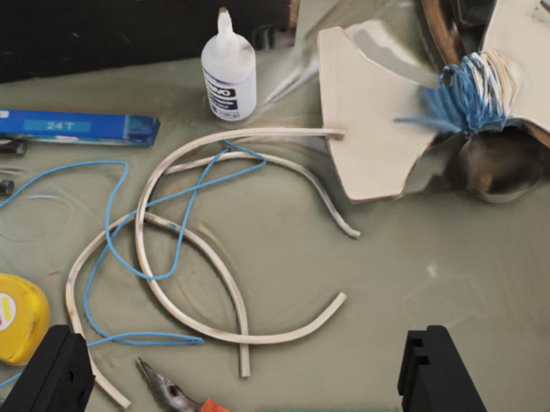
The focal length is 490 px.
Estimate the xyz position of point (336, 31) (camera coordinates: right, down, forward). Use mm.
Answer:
(64, -182, 516)

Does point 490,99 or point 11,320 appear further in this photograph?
point 490,99

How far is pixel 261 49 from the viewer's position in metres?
0.560

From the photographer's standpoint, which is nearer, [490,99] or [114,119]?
[490,99]

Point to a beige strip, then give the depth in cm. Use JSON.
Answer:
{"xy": [202, 243], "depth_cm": 48.3}

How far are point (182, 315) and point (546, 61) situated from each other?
17.03 inches

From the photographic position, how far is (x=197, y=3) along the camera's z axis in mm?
477

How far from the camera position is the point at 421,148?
18.68 inches

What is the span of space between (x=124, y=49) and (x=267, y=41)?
15.4 cm

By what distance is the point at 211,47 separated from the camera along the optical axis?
0.459 meters

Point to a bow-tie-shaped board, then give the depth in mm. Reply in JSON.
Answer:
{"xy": [490, 82], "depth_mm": 475}

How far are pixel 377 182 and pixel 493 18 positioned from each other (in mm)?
216

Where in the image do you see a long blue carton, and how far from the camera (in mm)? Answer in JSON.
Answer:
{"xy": [50, 121], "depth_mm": 514}

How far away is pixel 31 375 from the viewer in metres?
0.083

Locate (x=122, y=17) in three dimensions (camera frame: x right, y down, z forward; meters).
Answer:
(-0.148, -0.183, 0.480)

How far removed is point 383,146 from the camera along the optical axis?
0.475 metres

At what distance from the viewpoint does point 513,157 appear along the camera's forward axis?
49.0 centimetres

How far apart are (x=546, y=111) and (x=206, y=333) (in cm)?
38.3

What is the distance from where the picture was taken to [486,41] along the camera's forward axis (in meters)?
0.497

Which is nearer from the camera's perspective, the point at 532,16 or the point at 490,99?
the point at 490,99
